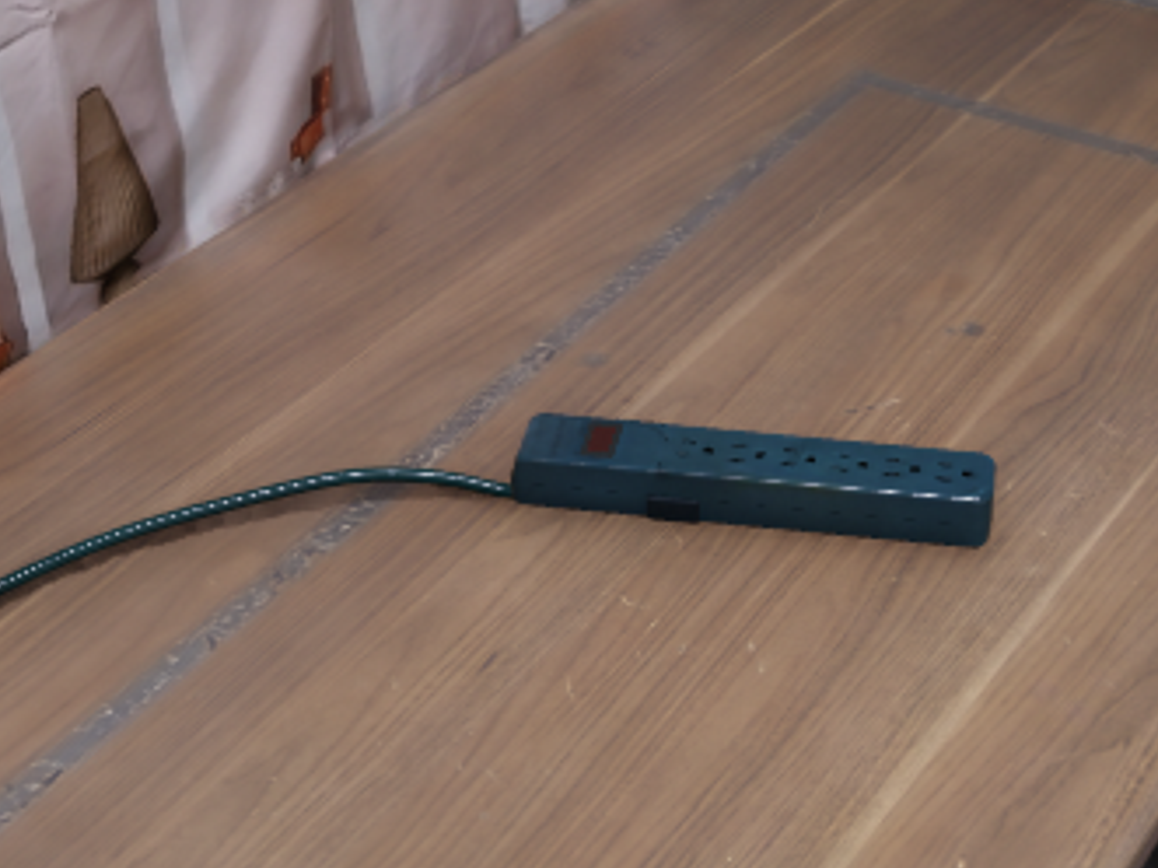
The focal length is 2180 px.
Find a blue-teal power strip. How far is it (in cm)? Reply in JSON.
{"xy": [858, 488], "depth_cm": 117.7}
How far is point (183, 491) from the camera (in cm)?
122.4
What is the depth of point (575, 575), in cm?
116.8
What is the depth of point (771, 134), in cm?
156.5
